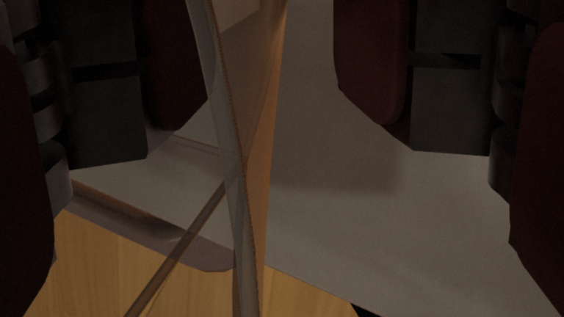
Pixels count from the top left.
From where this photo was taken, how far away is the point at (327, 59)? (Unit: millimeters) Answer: Around 259 mm.
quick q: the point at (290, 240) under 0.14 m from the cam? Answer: No.
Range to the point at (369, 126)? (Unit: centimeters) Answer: Around 26.3 cm.
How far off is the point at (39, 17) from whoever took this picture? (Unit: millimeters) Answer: Around 93 mm.
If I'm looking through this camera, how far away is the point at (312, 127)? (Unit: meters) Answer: Around 0.276 m.
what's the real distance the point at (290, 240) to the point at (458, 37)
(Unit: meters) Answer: Around 0.213 m.
